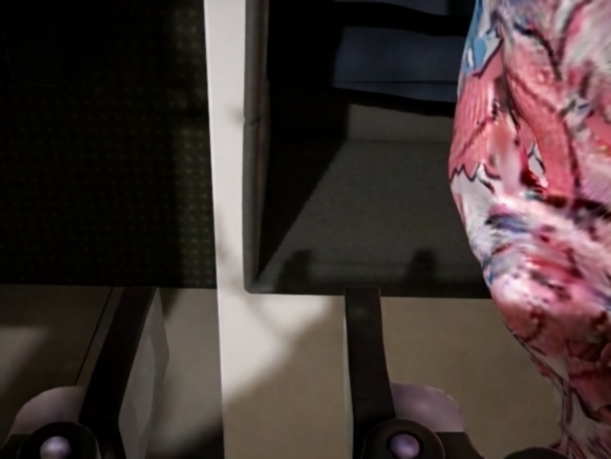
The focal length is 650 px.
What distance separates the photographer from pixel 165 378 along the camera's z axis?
3.977 feet

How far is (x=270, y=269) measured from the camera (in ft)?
0.842

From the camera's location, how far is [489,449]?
20.16 inches

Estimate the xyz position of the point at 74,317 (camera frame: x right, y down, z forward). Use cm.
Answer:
(-47.7, 18.1, 134.1)

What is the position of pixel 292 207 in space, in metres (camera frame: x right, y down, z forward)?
(-0.006, -0.010, 0.298)

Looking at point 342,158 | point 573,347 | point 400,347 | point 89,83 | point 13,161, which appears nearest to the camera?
point 573,347

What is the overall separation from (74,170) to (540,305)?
1.231 metres

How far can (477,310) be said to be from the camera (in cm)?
43.1

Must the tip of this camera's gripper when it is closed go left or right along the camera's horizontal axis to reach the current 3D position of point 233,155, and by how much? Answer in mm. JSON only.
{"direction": "left", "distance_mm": 29}

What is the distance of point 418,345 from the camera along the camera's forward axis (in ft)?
1.474

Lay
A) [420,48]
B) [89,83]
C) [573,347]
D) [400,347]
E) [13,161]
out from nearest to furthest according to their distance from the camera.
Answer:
[573,347], [420,48], [400,347], [89,83], [13,161]

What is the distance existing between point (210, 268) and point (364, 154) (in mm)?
1104

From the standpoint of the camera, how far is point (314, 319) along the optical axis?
43.6 cm

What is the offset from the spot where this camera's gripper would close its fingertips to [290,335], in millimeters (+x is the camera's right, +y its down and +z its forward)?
(1, 53, 299)

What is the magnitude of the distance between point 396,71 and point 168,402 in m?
0.994

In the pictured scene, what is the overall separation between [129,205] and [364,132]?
1.045 meters

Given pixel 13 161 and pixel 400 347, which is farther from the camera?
pixel 13 161

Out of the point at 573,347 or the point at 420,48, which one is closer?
the point at 573,347

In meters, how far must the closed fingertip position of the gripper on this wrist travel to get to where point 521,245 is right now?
0.078

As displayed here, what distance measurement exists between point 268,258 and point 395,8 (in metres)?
0.117

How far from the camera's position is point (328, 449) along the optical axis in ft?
1.682

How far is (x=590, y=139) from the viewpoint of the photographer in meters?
0.156

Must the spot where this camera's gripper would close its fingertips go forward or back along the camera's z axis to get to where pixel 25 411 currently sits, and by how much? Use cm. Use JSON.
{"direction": "back", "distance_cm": 3.3}

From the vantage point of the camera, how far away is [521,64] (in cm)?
16.3

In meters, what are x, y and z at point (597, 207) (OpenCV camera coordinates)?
(0.073, -0.005, 0.162)

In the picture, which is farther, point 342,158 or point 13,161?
point 13,161

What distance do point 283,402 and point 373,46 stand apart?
28.5cm
